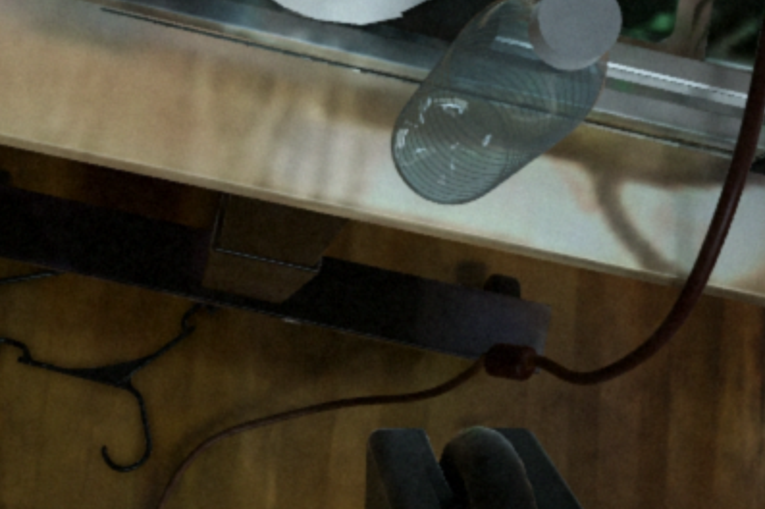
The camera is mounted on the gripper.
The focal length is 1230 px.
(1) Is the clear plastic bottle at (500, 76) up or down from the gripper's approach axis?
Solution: The gripper should go up.
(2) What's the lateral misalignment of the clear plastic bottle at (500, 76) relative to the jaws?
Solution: It's 76 millimetres to the right.
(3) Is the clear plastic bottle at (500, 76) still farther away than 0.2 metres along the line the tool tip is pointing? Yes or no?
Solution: yes
